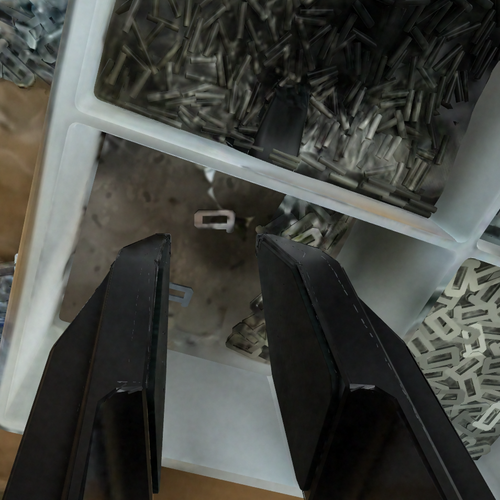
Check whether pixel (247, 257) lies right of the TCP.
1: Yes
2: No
1
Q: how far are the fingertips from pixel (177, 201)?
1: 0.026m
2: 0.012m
1
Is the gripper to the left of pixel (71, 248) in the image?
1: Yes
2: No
2
